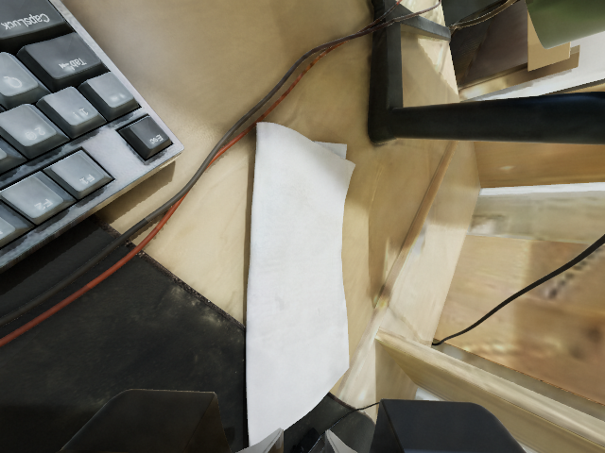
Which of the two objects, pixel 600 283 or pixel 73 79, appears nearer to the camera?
pixel 73 79

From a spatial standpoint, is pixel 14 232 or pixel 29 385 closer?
pixel 14 232

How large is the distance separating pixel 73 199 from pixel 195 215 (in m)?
0.073

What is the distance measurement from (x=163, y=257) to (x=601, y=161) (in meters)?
0.858

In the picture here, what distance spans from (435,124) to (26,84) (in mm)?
317

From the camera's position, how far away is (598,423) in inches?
7.46

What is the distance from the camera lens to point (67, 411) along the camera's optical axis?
0.443ft

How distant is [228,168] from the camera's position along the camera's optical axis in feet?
0.639

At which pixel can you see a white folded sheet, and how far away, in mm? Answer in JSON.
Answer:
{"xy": [286, 272], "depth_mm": 220}

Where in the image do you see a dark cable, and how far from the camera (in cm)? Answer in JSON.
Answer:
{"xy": [62, 286], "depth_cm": 12.8}

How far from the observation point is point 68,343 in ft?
0.438

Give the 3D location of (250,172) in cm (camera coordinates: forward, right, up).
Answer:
(20.8, -4.8, 5.0)

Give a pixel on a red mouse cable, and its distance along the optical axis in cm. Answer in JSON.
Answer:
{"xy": [10, 338], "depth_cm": 11.8}

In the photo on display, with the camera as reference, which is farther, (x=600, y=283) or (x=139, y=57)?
(x=600, y=283)

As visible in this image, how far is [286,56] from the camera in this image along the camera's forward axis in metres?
0.227

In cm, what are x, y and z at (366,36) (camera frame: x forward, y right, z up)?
(30.9, 8.6, 25.8)

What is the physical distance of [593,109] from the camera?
17.3cm

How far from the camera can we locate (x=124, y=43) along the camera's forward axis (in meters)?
0.146

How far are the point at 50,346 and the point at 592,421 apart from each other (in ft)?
1.322

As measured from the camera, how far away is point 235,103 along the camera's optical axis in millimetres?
196
